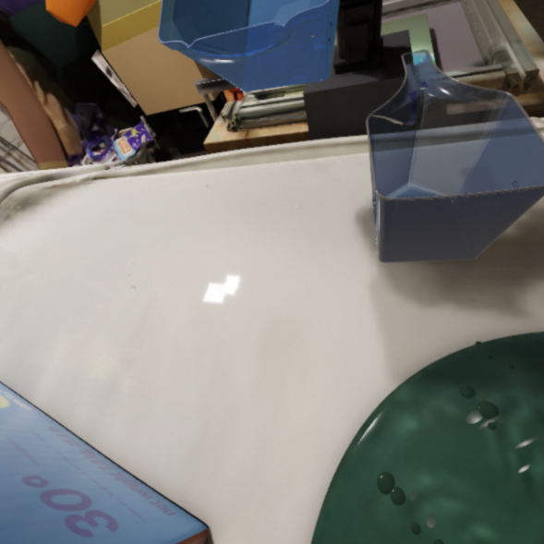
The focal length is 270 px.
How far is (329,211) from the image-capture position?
20.4cm

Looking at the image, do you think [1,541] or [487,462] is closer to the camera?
[1,541]

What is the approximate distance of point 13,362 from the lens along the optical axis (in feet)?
0.666

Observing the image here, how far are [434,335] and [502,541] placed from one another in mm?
75

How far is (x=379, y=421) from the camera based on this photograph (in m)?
0.123

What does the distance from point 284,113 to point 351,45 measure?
18.1 centimetres

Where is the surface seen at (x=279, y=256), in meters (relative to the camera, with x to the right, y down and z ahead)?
(0.005, -0.012, 0.193)

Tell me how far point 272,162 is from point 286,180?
0.315 feet

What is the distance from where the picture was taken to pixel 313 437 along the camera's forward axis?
0.131 m

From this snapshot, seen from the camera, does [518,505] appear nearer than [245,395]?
Yes

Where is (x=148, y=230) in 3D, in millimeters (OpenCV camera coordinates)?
(-111, -38, 246)

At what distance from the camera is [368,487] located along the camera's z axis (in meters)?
0.111

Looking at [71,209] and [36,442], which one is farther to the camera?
[71,209]

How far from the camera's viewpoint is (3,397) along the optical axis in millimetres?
164

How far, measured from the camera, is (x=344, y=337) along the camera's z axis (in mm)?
152

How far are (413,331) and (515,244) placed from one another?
0.081 metres

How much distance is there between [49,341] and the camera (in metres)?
0.205
